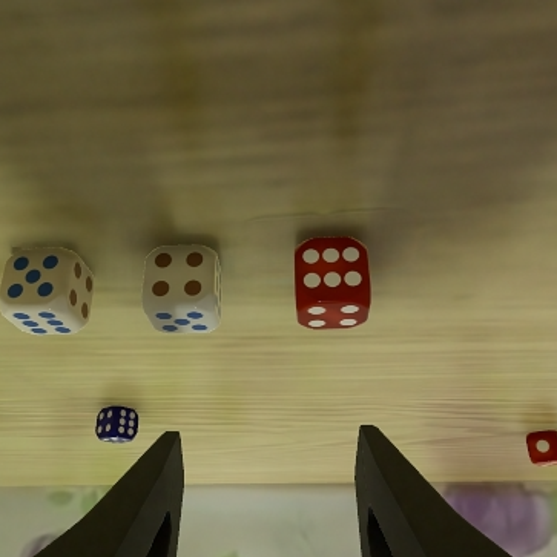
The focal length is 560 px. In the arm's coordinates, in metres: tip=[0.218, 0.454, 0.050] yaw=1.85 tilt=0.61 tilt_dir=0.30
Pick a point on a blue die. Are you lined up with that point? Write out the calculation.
Blue die: pixel (111, 421)
Going straight down, the gripper lands at: (267, 289)
Gap right in the image ~ -0.062 m
Gap up in the image ~ -0.100 m
Image right, in the arm's axes = (cos(yaw), sin(yaw)) = (cos(1.85), sin(1.85)) = (-0.276, 0.961)
Image up, in the arm's axes = (-sin(yaw), cos(yaw)) = (-0.961, -0.276)
Move = gap right * image right + gap up * image up = -0.062 * (-0.276, 0.961) + (-0.100) * (-0.961, -0.276) = (0.113, -0.032) m
Target = tip + move = (0.218, 0.454) + (0.113, -0.032) = (0.331, 0.422) m
Length of the move = sqrt(0.113**2 + (-0.032)**2) = 0.117 m
Lined up (within 0.02 m)? 0.117 >= 0.02, so no
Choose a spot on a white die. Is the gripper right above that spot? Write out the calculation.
White die: pixel (65, 303)
Going straight down, the gripper lands at: (267, 289)
Gap right in the image ~ -0.038 m
Gap up in the image ~ 0.019 m, ignoring height (the point only appears below the landing spot because of the viewpoint)
Image right, in the arm's axes = (cos(yaw), sin(yaw)) = (cos(1.85), sin(1.85)) = (-0.276, 0.961)
Image up, in the arm's axes = (-sin(yaw), cos(yaw)) = (-0.961, -0.276)
Move = gap right * image right + gap up * image up = -0.038 * (-0.276, 0.961) + 0.019 * (-0.961, -0.276) = (-0.008, -0.042) m
Target = tip + move = (0.218, 0.454) + (-0.008, -0.042) = (0.210, 0.412) m
Length of the move = sqrt((-0.008)**2 + (-0.042)**2) = 0.043 m
Lined up (within 0.02 m)? 0.043 >= 0.02, so no
